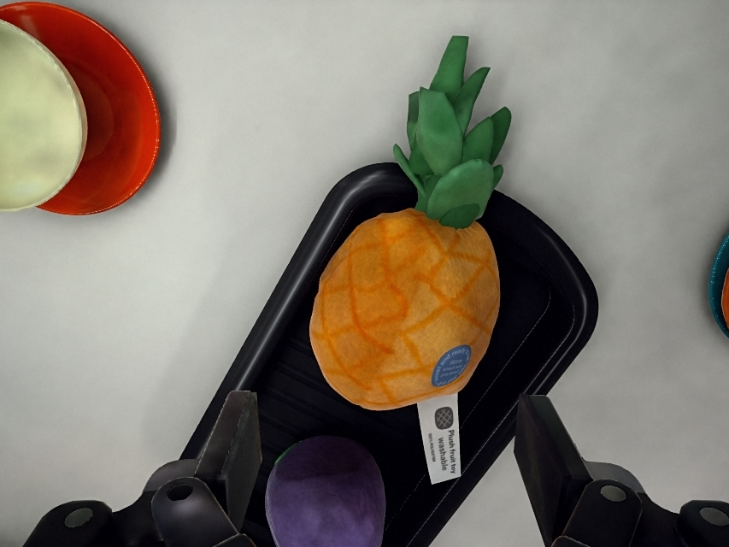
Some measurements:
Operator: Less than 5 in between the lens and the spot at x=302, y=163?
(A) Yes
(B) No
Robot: (B)
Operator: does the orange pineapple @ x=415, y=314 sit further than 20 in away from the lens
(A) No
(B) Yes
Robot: (A)
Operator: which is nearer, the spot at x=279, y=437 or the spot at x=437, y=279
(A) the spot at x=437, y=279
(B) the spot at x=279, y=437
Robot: (A)
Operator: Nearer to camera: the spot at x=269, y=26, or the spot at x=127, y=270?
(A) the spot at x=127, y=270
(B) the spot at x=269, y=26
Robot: (B)
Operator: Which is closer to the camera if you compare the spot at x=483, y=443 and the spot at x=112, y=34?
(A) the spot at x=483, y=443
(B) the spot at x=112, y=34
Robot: (B)
